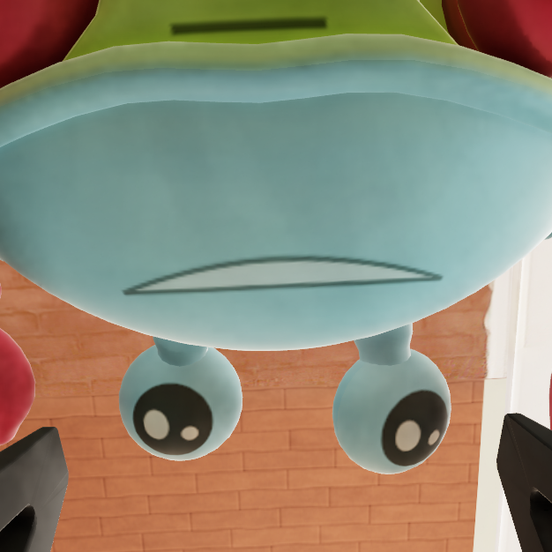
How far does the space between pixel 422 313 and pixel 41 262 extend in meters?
0.06

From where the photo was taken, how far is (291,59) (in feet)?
0.19

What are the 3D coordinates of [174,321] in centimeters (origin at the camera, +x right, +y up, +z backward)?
(-1.6, -0.7, -8.4)

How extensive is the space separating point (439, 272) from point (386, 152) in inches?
0.87

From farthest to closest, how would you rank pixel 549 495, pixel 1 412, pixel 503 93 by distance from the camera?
pixel 1 412 > pixel 549 495 > pixel 503 93

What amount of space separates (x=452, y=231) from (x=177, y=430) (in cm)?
6.9

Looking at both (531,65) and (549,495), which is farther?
(549,495)

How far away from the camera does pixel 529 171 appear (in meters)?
0.07

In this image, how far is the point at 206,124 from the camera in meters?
0.06

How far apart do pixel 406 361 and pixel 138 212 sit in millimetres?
65

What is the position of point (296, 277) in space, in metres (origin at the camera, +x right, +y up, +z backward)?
(0.003, 0.000, -0.074)

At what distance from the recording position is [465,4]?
6.7 centimetres

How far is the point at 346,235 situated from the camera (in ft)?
0.23

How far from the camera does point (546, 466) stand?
0.09 metres

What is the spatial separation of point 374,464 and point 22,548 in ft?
0.22

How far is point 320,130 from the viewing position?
64 millimetres

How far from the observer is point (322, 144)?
2.53 inches

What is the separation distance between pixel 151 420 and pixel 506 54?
0.09 metres

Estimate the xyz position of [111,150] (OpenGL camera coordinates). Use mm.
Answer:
(-20, 15, -66)

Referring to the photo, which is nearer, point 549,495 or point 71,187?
point 71,187

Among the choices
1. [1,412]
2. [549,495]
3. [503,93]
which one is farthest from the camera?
[1,412]

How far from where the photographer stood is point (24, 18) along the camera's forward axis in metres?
0.06
